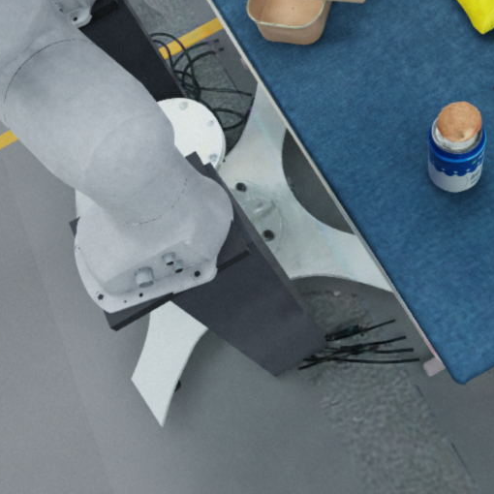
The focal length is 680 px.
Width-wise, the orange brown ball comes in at 0.048m.
